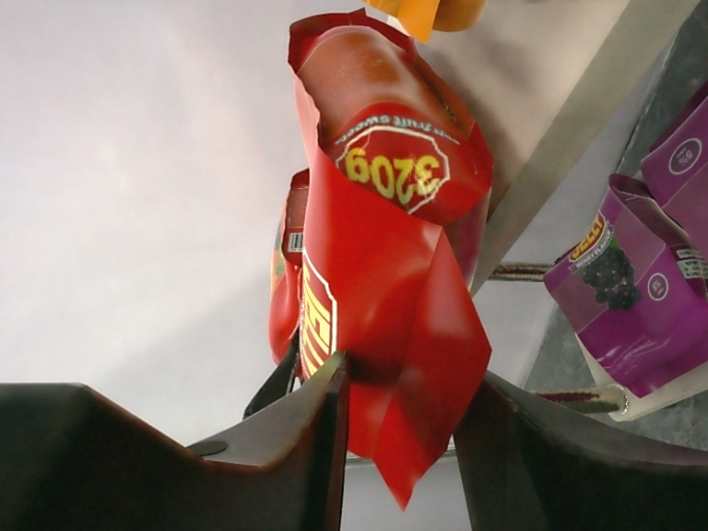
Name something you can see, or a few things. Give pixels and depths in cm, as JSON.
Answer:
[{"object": "red candy bag", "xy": [377, 155], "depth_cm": 10.2}]

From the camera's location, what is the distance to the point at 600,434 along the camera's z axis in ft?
0.20

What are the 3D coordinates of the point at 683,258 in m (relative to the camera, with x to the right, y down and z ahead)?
(0.256, -0.006, 0.310)

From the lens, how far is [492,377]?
0.10m

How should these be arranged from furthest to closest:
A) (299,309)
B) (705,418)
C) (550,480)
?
(705,418) > (299,309) > (550,480)

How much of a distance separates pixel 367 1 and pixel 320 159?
38 mm

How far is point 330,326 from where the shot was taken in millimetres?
123

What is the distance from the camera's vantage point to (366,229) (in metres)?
0.09

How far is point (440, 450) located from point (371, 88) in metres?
0.10

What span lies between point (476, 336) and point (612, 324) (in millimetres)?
382

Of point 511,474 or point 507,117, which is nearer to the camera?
point 511,474

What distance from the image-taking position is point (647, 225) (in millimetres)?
337

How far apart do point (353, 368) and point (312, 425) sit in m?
0.06

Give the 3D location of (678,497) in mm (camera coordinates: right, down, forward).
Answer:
(29, 20, 35)

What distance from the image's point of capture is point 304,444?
0.207 ft

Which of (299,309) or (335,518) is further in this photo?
(299,309)

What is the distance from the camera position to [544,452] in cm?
6.2

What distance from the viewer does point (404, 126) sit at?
0.10m
